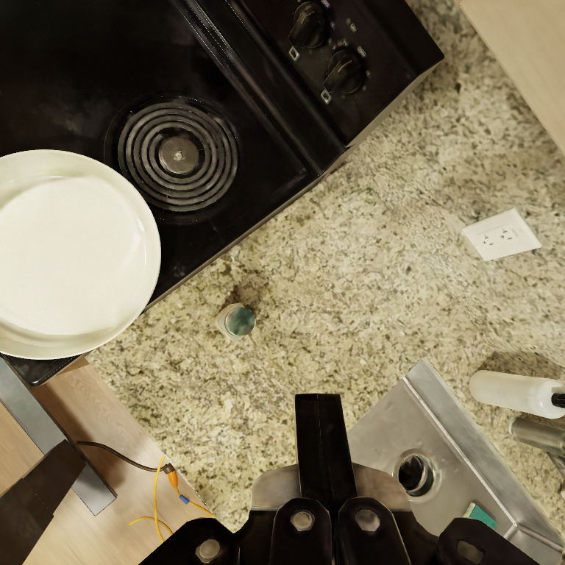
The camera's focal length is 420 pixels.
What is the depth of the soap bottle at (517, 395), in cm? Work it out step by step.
Real size: about 6.0 cm
Endpoints: (515, 409), (520, 375)
Size in pixels = sqrt((520 - 515)^2 + (409 - 375)^2) = 34 px
Depth = focal length * real size / size in pixels = 420 * 6.0 / 34 = 74.1 cm
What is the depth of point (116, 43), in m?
0.693
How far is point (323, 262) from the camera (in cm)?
80.1
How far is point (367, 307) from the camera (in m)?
0.813
